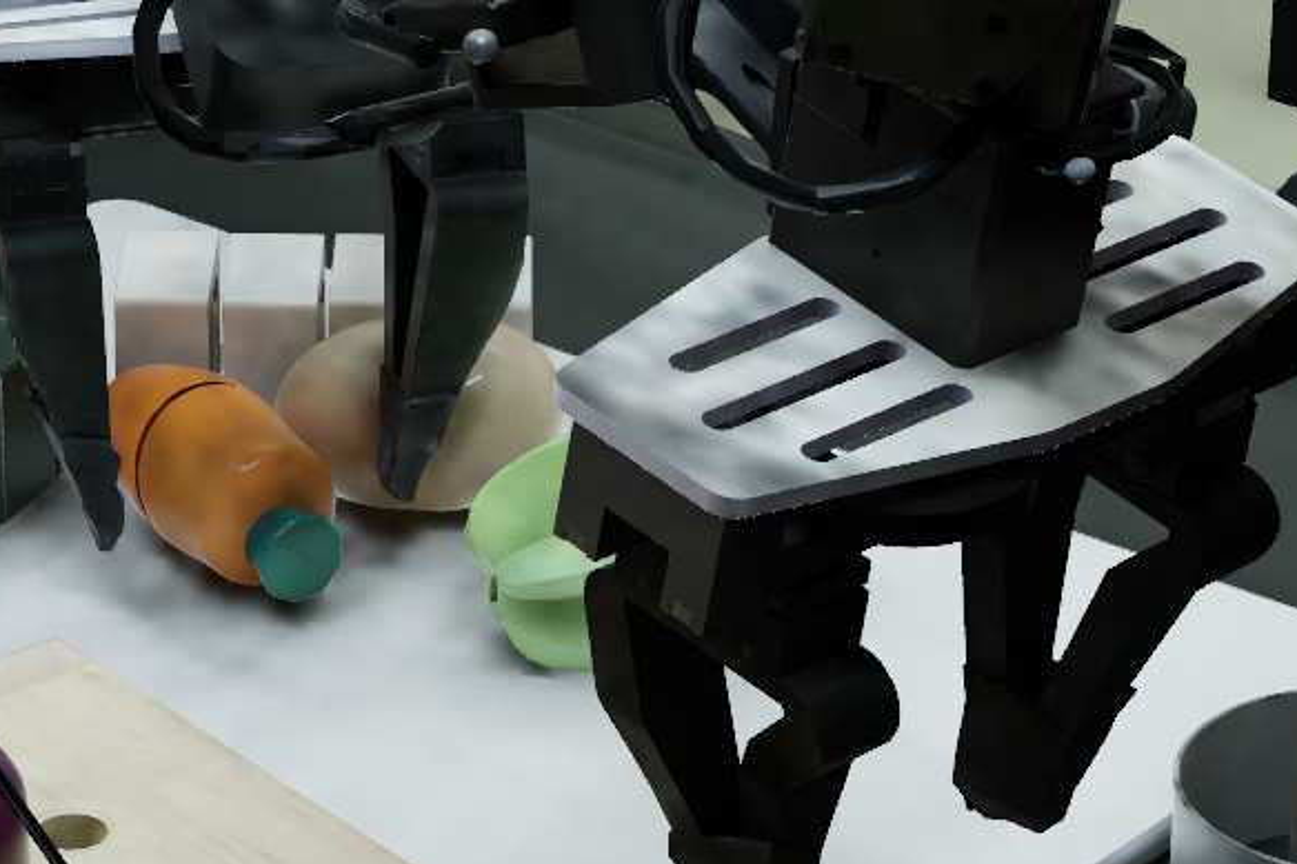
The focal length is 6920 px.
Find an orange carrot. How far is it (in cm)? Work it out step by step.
Pixel: (229, 456)
Edge pixels: (159, 415), (328, 583)
Span in pixels = √((328 − 159)² + (583 − 415)²) = 238 px
True span ≈ 5.3 cm
Distance = focal length × true span / span in pixels = 6920 × 5.3 / 238 = 154.1 cm
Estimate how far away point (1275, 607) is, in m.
1.452
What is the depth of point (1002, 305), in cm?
110.4
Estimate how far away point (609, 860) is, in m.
1.358
